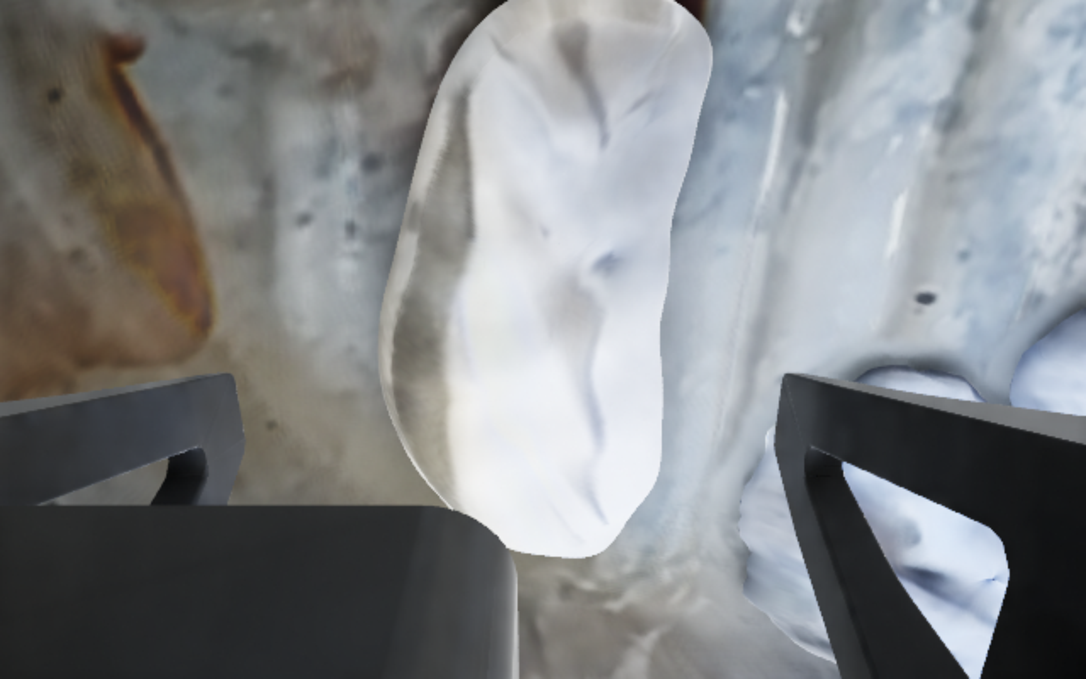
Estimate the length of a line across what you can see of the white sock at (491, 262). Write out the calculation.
Physical size ≈ 5.4 cm
Opposite edges: (395, 250), (666, 285)
Apparent size = √((666 - 395)² + (285 - 250)²) = 273 px
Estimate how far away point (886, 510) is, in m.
0.179
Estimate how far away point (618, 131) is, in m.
0.138
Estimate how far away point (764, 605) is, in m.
0.192
